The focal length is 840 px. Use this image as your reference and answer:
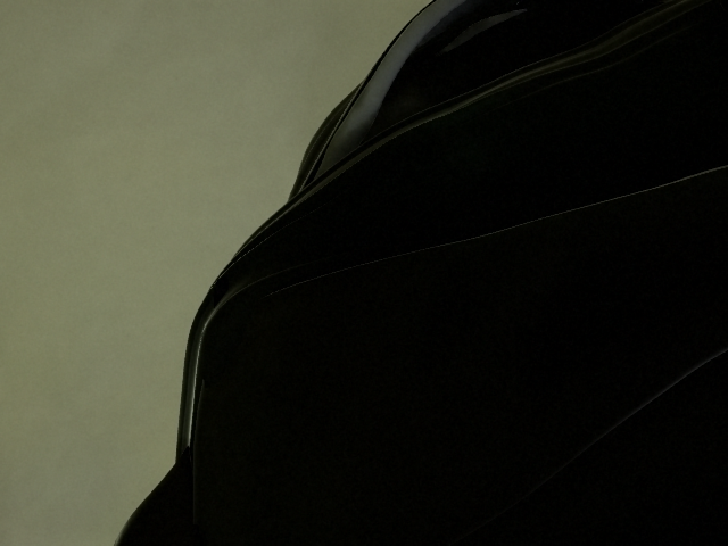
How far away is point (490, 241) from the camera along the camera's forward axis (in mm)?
209

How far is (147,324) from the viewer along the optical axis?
0.519m

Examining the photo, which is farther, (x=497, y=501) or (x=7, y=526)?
(x=7, y=526)

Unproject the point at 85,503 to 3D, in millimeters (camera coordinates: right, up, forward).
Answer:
(-180, -149, 544)

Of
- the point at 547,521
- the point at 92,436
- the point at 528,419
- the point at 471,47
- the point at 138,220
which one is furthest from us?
the point at 92,436

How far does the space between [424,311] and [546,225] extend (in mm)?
37

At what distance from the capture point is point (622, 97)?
0.234 m

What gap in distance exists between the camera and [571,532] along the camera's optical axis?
0.798 ft

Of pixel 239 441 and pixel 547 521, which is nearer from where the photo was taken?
pixel 239 441

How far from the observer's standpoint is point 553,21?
0.316 m

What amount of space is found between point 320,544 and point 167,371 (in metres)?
0.346

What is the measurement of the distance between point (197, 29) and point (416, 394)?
1.088 feet

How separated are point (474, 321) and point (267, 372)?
5.4 cm

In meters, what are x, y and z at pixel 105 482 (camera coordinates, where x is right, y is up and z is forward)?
(-0.167, -0.136, 0.544)

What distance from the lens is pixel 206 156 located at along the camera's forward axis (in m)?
0.498

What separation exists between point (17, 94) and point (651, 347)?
0.373 meters

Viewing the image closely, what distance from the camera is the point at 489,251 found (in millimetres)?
208

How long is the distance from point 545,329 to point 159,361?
1.216 ft

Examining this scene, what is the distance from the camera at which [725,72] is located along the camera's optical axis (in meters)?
0.235

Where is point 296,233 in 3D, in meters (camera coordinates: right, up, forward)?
(-0.019, 0.011, 0.234)

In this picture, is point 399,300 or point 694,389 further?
point 694,389

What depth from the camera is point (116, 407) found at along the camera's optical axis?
0.530 meters

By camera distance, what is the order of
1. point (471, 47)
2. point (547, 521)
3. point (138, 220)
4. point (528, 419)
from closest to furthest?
1. point (528, 419)
2. point (547, 521)
3. point (471, 47)
4. point (138, 220)
